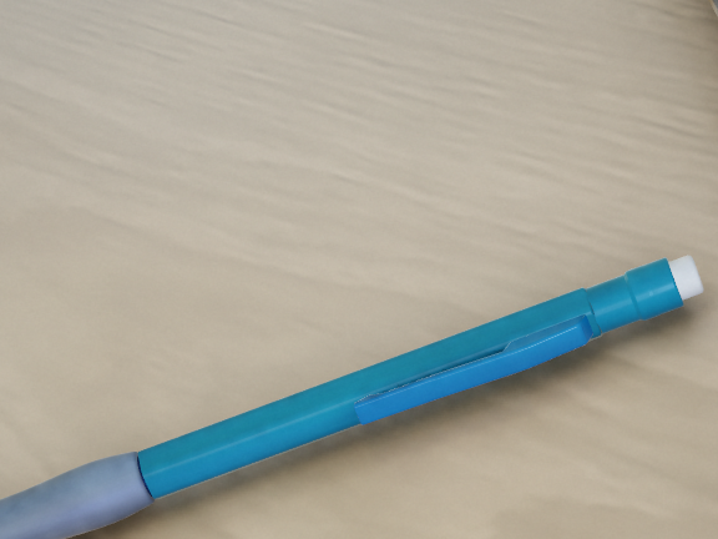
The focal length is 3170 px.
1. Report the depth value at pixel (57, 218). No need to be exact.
approximately 63 cm
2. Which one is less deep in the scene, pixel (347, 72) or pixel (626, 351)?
pixel (626, 351)
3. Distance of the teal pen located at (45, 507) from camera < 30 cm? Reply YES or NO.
NO
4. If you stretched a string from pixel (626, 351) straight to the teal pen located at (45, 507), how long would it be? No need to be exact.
approximately 9 cm
